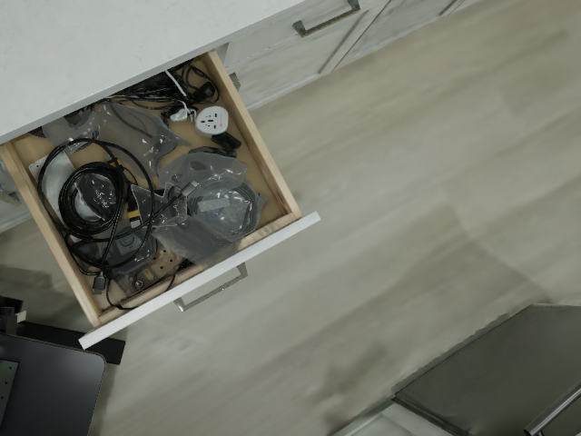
**Can you estimate how far the black cable plug seen at (101,281) is from the spot at pixel (105,103), in feet? Roughly is fine.**
1 foot

**Depth comparison between the spot at pixel (462,183) and the translucent plastic bag seen at (172,232): which is farther?**
The spot at pixel (462,183)

**Please compare the spot at pixel (434,254) and the spot at pixel (105,103) and say which is nearer to the camera.**
The spot at pixel (105,103)

**farther from camera: the black cable plug seen at (101,281) than the spot at pixel (562,391)? Answer yes or no.**
No

**So how far is the spot at pixel (579,366) from the translucent plastic bag seen at (172,232), in feet? Roughly is fine.**
3 feet

**Is the spot at pixel (498,328) at less than 9.5 feet from the camera? Answer yes or no.**
Yes

